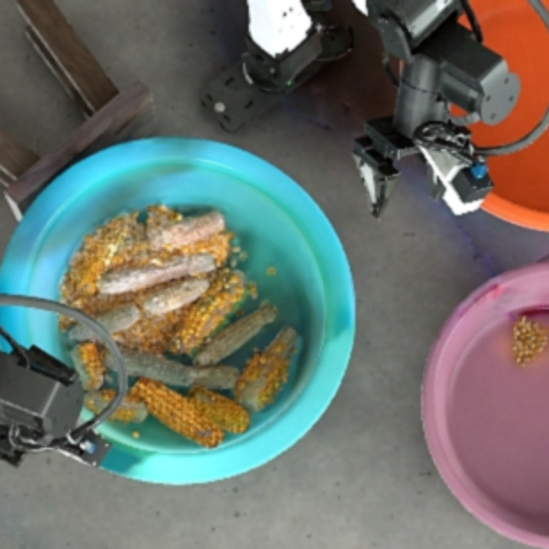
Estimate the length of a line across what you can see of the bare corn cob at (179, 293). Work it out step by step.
Physical size ≈ 9.1 cm
Opposite edges: (140, 307), (209, 283)
Size in the image = √((209 - 140)² + (307 - 283)²) = 73 px
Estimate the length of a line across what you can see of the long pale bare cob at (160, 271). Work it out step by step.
Physical size ≈ 15.1 cm
Opposite edges: (97, 287), (214, 259)
Size in the image = √((214 - 97)² + (287 - 259)²) = 120 px
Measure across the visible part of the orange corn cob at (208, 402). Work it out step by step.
Physical size ≈ 8.9 cm
Opposite edges: (188, 389), (246, 427)
Size in the image = √((246 - 188)² + (427 - 389)²) = 69 px
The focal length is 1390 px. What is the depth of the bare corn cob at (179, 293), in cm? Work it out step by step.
Depth = focal length × physical size / size in the image = 1390 × 9.1 / 73 = 173.3 cm
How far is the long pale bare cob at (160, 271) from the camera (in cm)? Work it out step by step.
Depth = focal length × physical size / size in the image = 1390 × 15.1 / 120 = 174.9 cm
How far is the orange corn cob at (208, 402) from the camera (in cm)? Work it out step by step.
Depth = focal length × physical size / size in the image = 1390 × 8.9 / 69 = 179.3 cm
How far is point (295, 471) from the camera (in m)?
1.785
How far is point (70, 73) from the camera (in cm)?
169.9
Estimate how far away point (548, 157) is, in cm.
189.4
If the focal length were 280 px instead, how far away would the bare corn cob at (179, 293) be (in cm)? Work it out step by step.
Depth = focal length × physical size / size in the image = 280 × 9.1 / 73 = 34.9 cm
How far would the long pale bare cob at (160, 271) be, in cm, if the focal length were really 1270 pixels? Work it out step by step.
Depth = focal length × physical size / size in the image = 1270 × 15.1 / 120 = 159.8 cm
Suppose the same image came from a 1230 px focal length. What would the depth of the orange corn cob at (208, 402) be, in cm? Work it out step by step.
Depth = focal length × physical size / size in the image = 1230 × 8.9 / 69 = 158.7 cm
